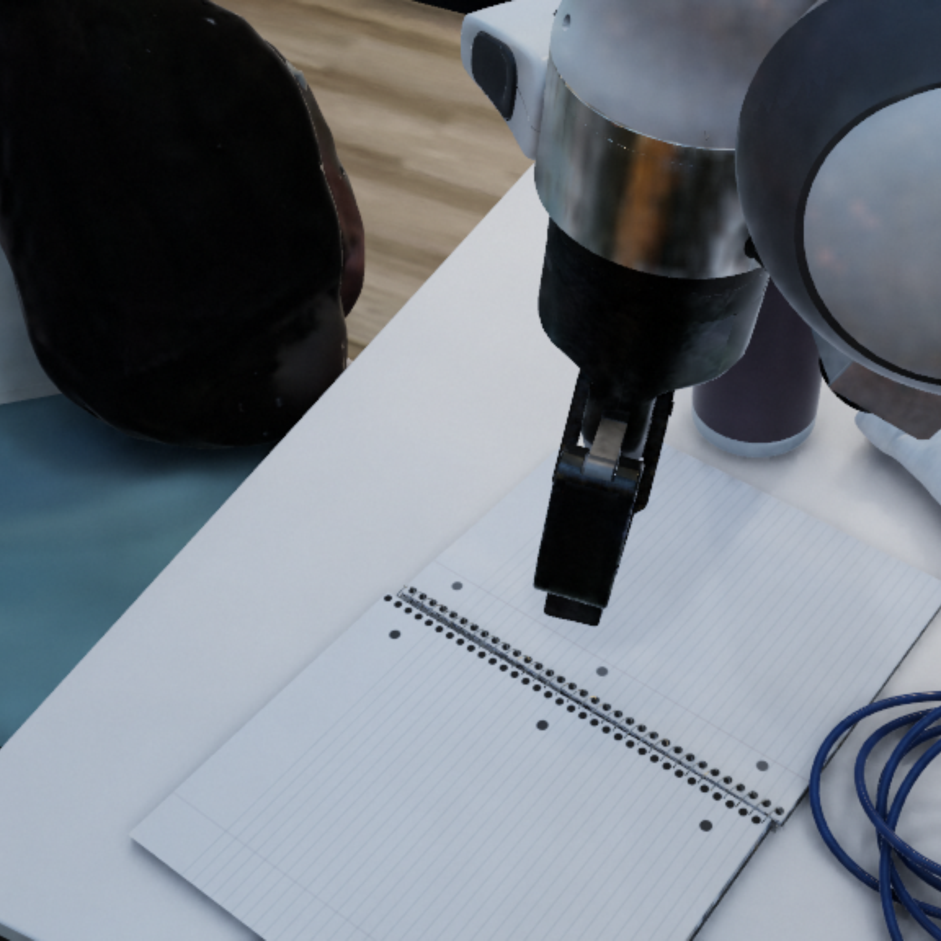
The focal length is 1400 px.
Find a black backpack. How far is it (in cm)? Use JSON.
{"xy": [111, 116], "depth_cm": 113.9}
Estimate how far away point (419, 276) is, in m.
2.256
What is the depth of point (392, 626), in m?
0.822
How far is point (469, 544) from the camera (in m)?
0.872
